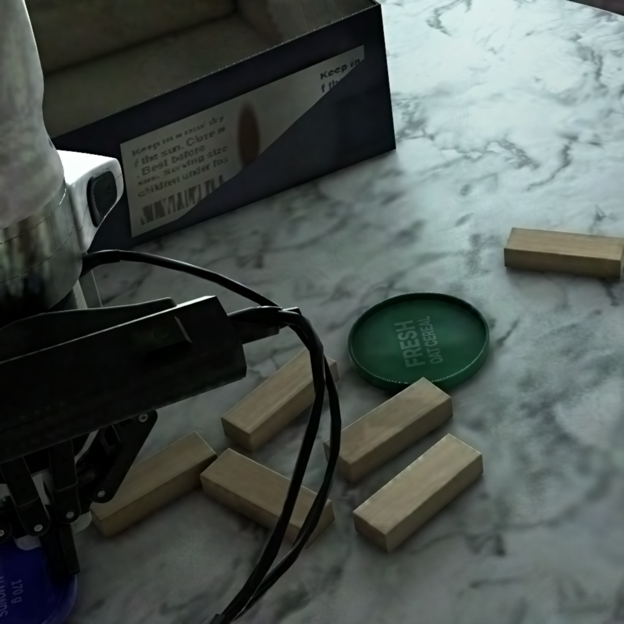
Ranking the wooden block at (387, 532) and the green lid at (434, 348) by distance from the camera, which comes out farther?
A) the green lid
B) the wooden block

A

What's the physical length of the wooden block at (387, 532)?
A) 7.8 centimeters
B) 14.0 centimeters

A

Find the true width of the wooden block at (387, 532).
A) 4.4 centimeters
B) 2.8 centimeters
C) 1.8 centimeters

B

